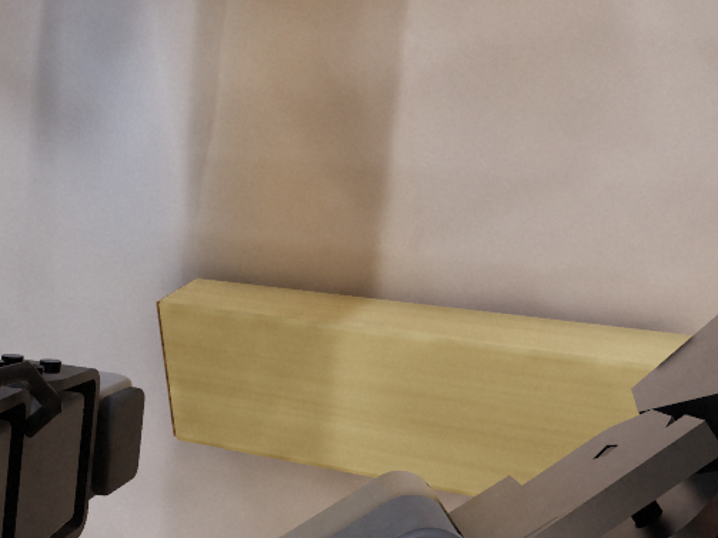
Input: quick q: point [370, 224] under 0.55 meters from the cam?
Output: Yes.
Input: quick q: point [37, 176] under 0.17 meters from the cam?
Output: No.
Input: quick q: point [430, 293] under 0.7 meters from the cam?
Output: Yes.
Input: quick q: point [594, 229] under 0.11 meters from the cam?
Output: No.
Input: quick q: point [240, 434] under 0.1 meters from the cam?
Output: No.
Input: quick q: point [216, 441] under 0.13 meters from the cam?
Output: No.
